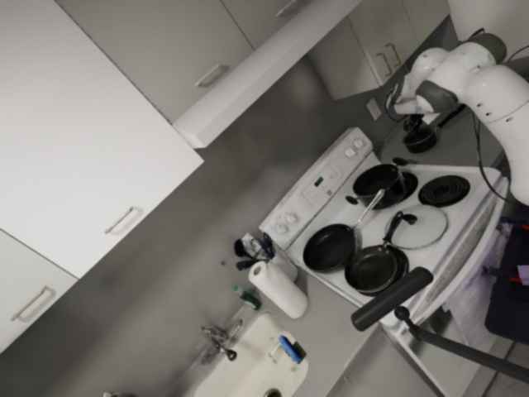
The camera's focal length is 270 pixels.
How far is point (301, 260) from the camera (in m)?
1.363
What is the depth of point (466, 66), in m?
0.668
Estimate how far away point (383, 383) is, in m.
0.988
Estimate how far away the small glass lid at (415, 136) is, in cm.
135.9
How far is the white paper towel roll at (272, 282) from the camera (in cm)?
114.7
